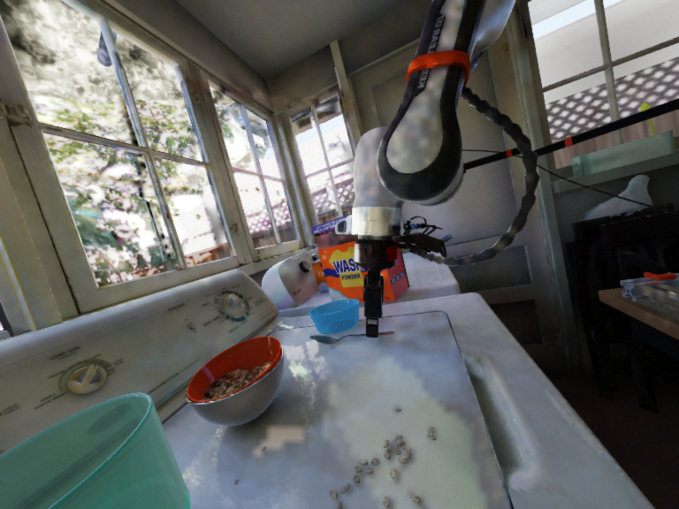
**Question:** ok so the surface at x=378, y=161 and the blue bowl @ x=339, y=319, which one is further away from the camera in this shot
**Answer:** the blue bowl @ x=339, y=319

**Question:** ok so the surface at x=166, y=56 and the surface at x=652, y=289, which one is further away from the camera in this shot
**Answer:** the surface at x=166, y=56

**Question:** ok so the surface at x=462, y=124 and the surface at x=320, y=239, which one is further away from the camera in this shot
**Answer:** the surface at x=462, y=124

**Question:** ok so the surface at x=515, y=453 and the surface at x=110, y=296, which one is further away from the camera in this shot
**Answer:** the surface at x=110, y=296

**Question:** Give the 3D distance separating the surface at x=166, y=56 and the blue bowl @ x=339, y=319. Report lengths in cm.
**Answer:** ~124.4cm

